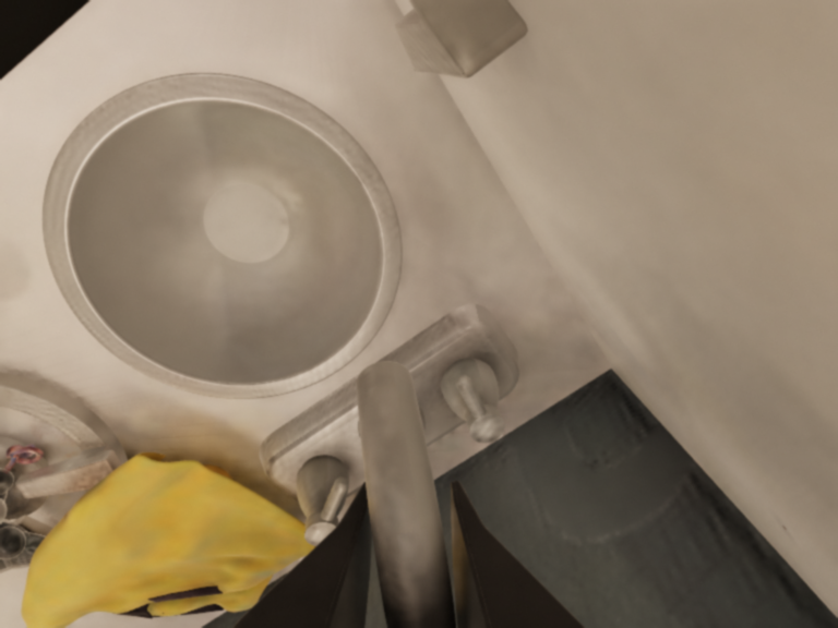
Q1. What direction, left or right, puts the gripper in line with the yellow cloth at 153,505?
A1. left

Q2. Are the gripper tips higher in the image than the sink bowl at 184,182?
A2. no

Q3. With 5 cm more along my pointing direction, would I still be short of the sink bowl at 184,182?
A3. yes

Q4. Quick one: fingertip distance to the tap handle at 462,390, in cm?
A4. approximately 6.5 cm

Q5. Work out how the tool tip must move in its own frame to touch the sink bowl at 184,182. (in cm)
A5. 12.4 cm to the left, then 11.7 cm up, then 12.1 cm forward

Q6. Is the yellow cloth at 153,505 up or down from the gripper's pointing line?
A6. down

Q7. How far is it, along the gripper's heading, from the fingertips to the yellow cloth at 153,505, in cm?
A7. approximately 8.7 cm

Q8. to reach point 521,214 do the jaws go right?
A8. yes

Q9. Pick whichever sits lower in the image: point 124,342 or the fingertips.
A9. the fingertips

